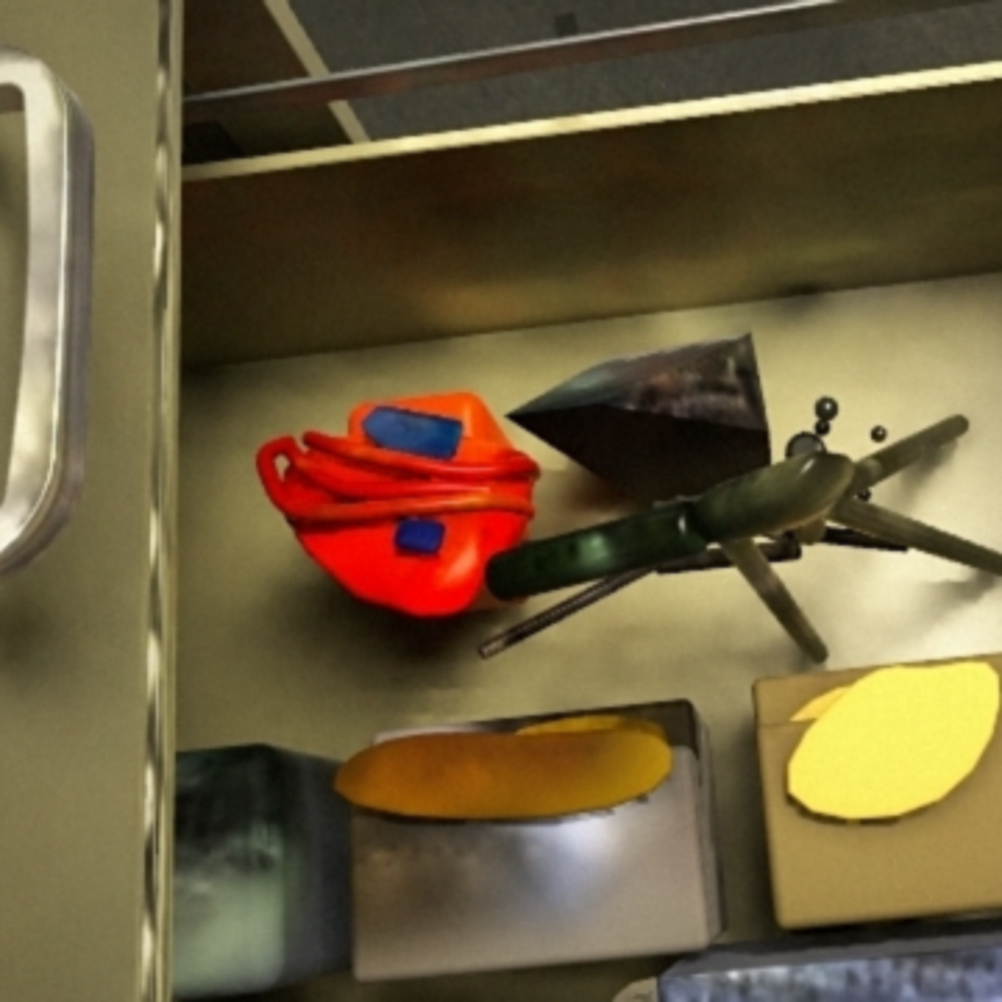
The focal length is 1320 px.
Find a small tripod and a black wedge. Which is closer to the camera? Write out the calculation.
Small tripod: at (613, 549), depth ≈ 39.3 cm
Black wedge: at (605, 421), depth ≈ 49.6 cm
Depths: 39.3 < 49.6
Closer to the camera: small tripod
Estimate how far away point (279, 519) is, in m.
0.62
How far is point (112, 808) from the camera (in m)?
0.27
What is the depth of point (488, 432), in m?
0.54
